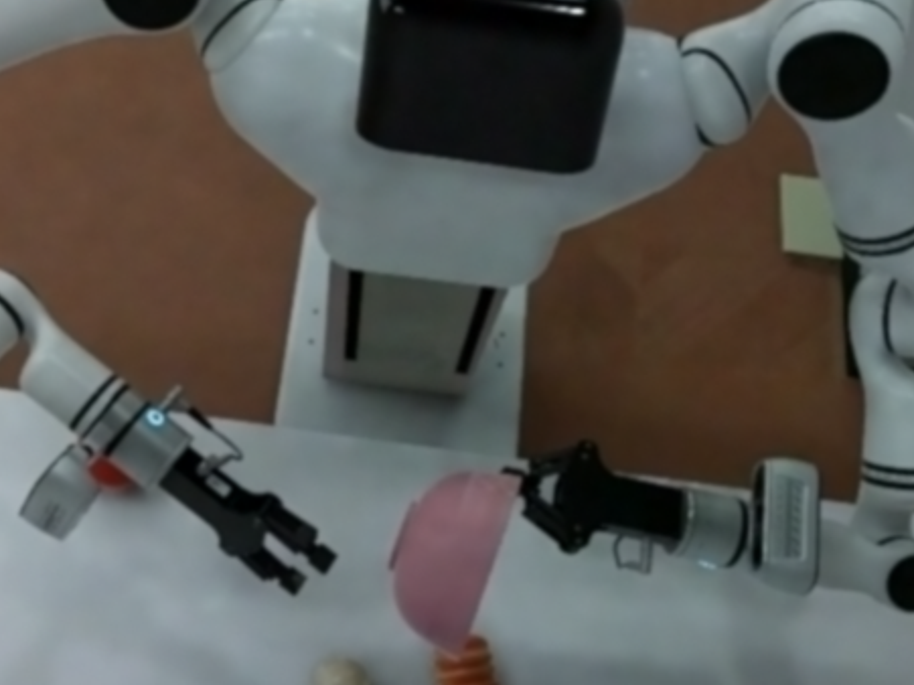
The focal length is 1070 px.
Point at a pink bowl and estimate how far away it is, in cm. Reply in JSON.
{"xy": [457, 529], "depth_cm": 77.1}
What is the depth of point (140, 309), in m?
2.040
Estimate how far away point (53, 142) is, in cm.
217.2
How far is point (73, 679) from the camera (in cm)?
107.1
